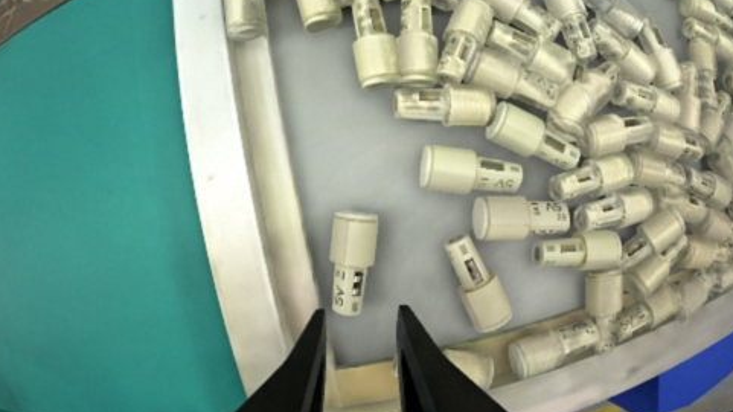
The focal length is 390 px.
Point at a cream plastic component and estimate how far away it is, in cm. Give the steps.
Location: (346, 232)
Opposite edges: (346, 315), (356, 212)
Size in the image = √((356 - 346)² + (315 - 212)²) = 103 px
Physical size ≈ 4.5 cm
Depth = focal length × physical size / size in the image = 390 × 4.5 / 103 = 17.0 cm
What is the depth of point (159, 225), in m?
0.191
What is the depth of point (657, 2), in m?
0.172
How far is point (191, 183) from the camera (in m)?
0.189
